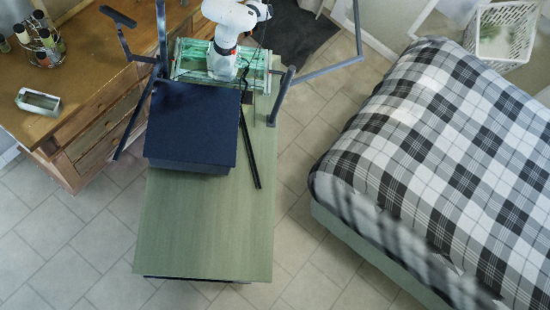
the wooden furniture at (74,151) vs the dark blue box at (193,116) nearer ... dark blue box
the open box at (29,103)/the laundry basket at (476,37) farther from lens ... laundry basket
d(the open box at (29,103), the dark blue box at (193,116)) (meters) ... 0.73
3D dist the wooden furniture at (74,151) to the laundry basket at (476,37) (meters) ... 2.59
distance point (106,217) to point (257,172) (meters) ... 1.14
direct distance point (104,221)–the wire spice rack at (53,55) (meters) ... 1.06
